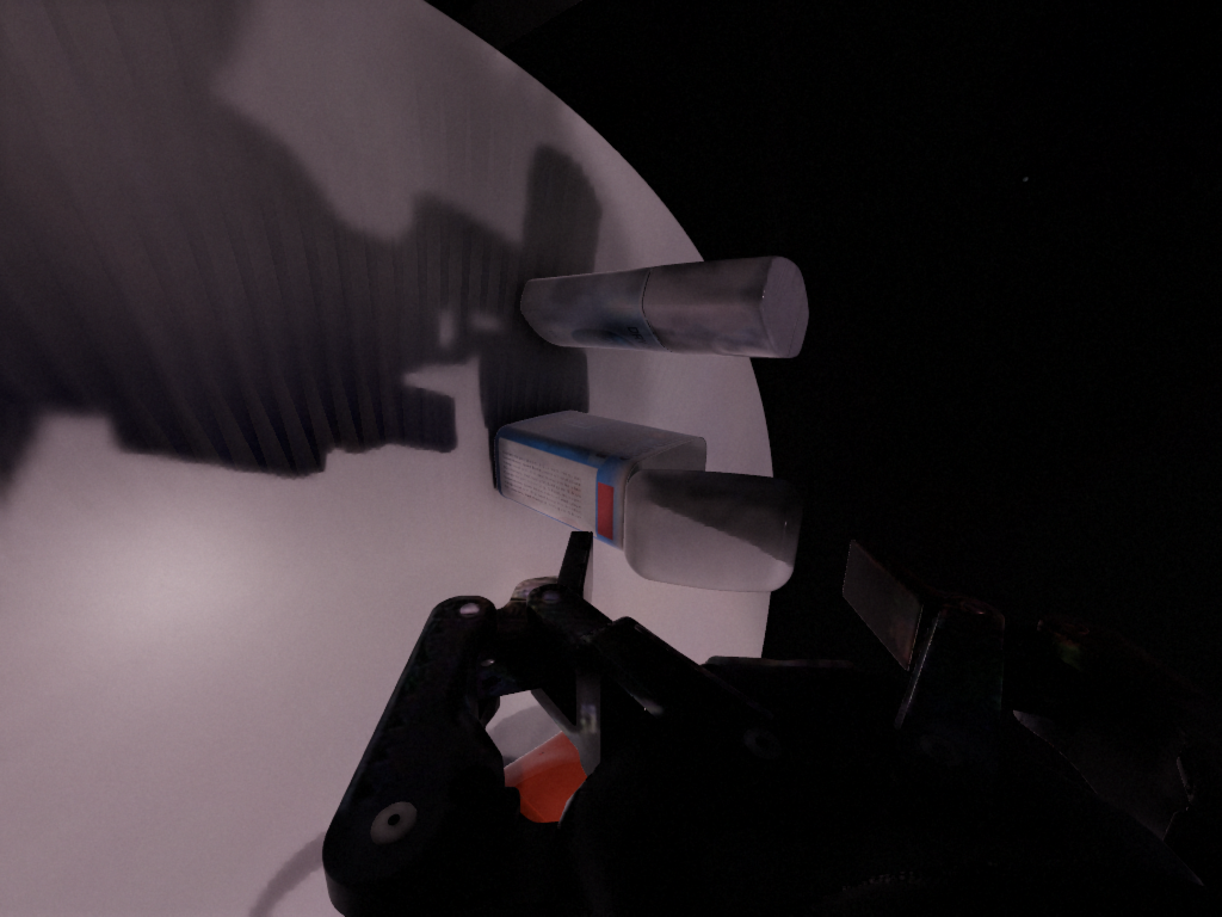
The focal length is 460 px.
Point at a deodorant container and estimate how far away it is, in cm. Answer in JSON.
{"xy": [621, 295], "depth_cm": 17.5}
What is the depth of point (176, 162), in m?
0.12
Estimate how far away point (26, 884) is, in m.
0.13
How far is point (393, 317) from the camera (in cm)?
17.4
